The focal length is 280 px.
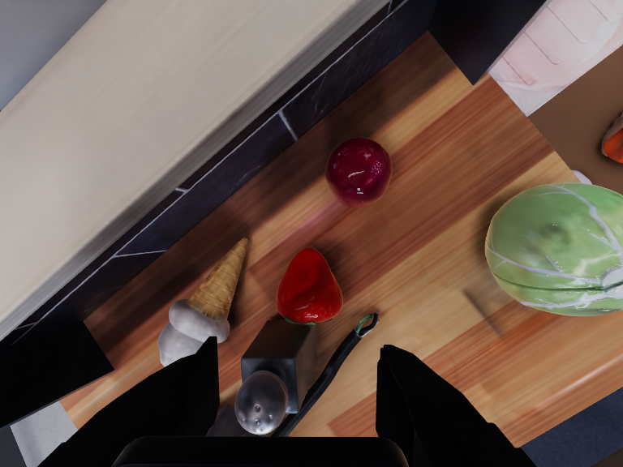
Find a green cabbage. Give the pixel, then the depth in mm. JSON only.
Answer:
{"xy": [569, 239], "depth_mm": 114}

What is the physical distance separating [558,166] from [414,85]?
10.0 cm

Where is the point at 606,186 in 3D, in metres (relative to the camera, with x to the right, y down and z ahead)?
(0.268, -0.042, 0.250)

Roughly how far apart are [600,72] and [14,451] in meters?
1.46

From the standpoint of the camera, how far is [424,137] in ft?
0.58

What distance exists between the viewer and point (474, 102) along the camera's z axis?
0.566 ft

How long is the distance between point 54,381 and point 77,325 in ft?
0.14

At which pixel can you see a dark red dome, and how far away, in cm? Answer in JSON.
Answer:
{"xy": [364, 165], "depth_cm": 14.4}

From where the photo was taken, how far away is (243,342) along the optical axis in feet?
0.65

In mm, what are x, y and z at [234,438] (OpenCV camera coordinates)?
(-7, 20, 27)

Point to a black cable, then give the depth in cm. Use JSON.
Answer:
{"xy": [332, 367], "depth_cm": 17.2}

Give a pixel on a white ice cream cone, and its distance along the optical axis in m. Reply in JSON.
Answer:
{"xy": [208, 318], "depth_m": 0.167}

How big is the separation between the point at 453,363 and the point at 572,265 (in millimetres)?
96

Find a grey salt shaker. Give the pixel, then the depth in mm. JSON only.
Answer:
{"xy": [285, 361], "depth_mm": 136}

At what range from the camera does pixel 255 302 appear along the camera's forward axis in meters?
0.20

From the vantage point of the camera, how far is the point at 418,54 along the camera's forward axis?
17.7 centimetres

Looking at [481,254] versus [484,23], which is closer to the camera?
[484,23]

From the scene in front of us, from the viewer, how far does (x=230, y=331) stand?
0.20m

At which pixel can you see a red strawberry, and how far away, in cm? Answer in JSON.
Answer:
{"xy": [316, 291], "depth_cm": 15.2}

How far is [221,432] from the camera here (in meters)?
0.18

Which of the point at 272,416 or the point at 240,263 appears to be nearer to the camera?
the point at 272,416

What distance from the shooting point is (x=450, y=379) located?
17.8cm
